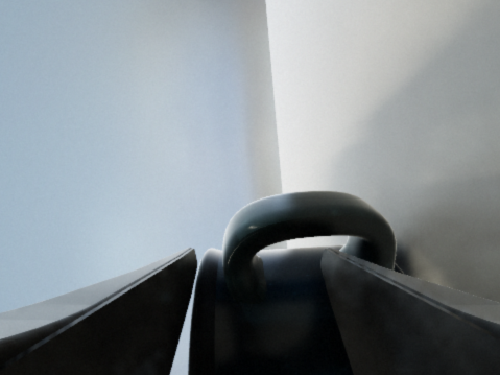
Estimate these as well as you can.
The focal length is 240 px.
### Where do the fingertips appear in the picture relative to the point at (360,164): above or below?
below

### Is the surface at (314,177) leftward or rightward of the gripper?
right

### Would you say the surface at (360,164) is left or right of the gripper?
right

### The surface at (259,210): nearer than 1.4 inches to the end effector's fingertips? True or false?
true

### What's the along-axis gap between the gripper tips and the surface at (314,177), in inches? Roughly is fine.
approximately 5 inches

